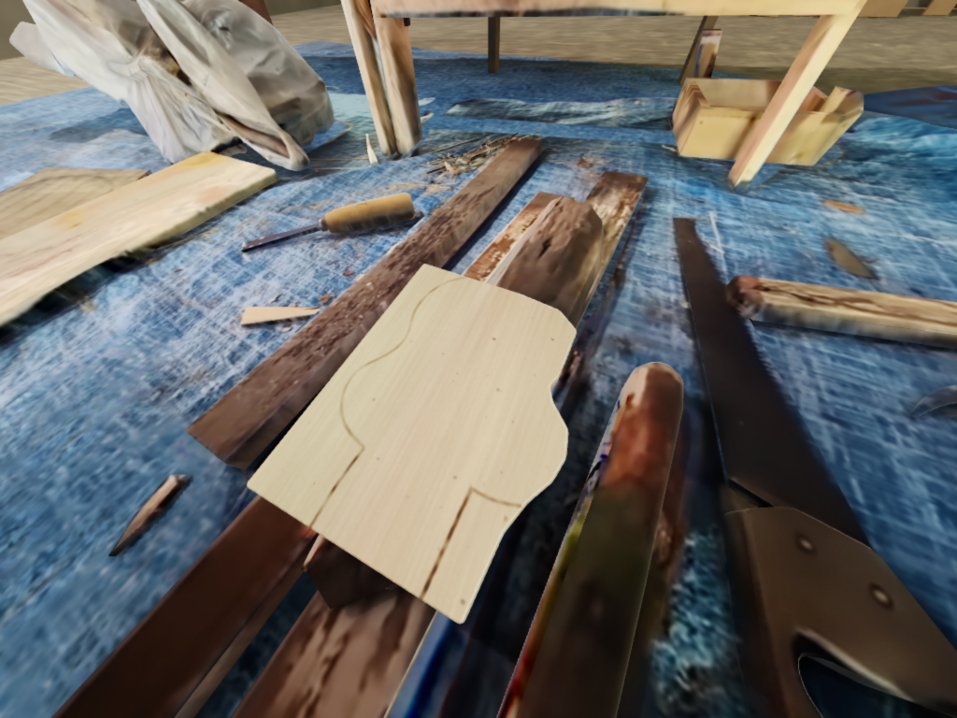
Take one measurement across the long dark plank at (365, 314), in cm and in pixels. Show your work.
Physical span ~ 47.1 cm
Opposite edges: (211, 452), (513, 183)
Span in pixels = sqrt((513 - 211)**2 + (452 - 183)**2) = 404 px
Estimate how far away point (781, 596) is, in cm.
14.2
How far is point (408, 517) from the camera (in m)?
0.14
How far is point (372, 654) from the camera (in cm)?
13.5
